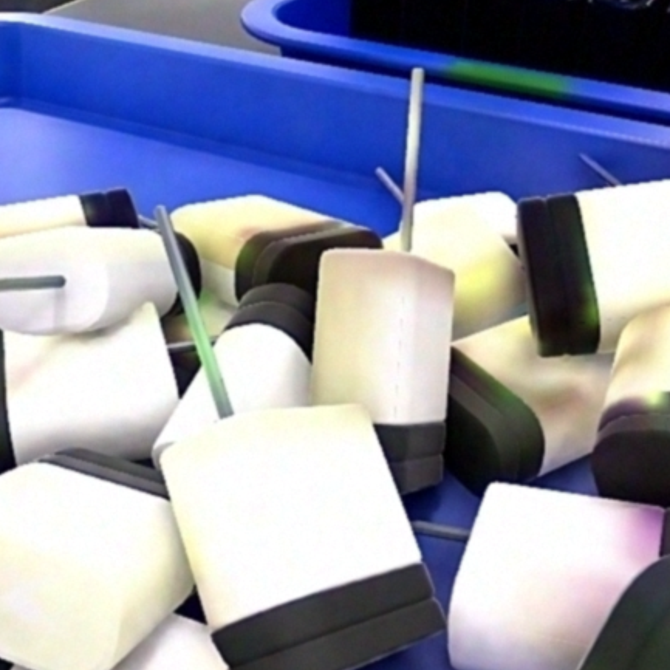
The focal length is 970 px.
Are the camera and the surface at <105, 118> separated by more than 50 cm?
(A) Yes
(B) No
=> (B)
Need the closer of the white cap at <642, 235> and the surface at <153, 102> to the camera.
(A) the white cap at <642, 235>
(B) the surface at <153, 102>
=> (A)
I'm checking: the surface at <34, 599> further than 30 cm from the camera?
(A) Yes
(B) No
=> (B)
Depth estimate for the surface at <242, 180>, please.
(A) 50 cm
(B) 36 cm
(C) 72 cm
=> (B)
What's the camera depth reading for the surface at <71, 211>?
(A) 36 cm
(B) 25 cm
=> (B)
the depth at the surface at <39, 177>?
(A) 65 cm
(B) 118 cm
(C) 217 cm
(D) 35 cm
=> (D)
